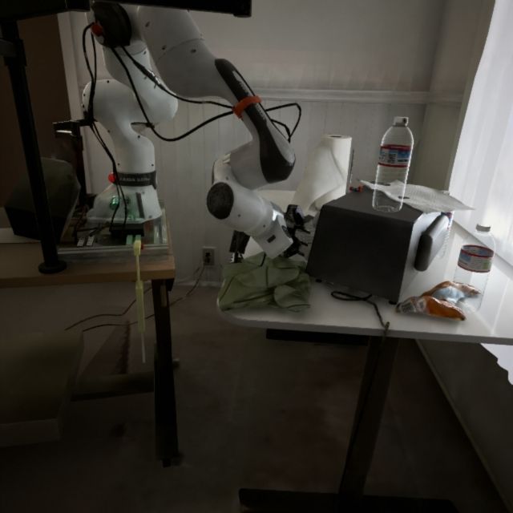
the water bottle @ (386, 194) longest visible dimension ... 18.2 cm.
closest between the paper towel @ (433, 200) and the orange snack bag @ (426, 305) ... The orange snack bag.
lens-to-power cord @ (364, 299) distance ... 90.0 cm.
the water bottle @ (386, 194) width, estimated ... 6.2 cm.
